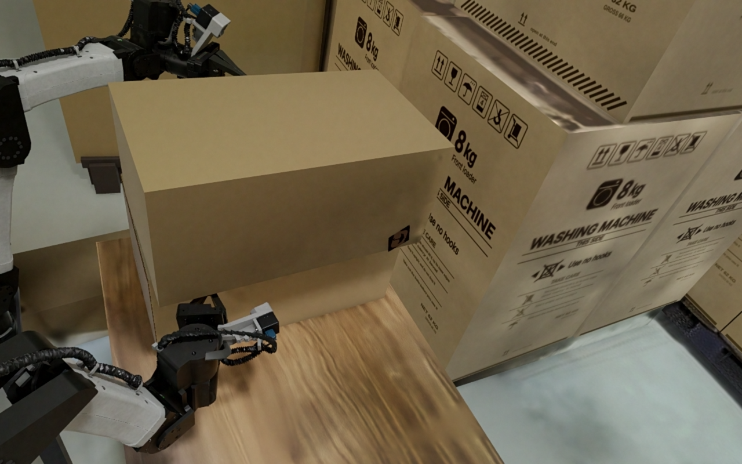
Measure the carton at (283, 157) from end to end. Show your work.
Physical size ≈ 50.0 cm
Edge pixels: (126, 196), (430, 122)
Size in the image = √((430 − 126)² + (196 − 122)²) = 313 px
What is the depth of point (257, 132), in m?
0.750
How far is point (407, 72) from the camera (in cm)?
151.2
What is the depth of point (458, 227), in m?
1.420
